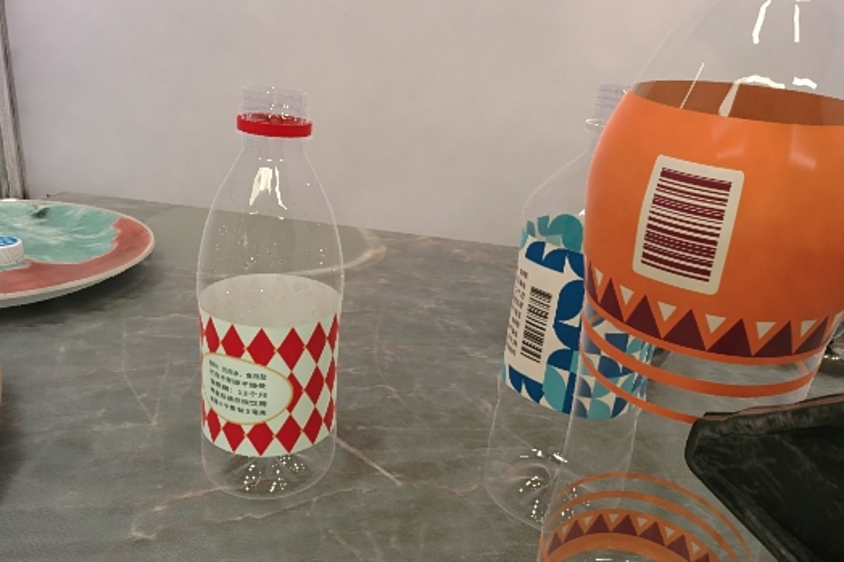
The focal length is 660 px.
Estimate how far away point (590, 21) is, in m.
0.648
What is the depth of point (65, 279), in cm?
46.8
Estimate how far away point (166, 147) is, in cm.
69.0
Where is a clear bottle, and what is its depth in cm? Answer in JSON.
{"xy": [266, 214], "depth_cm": 24.5}
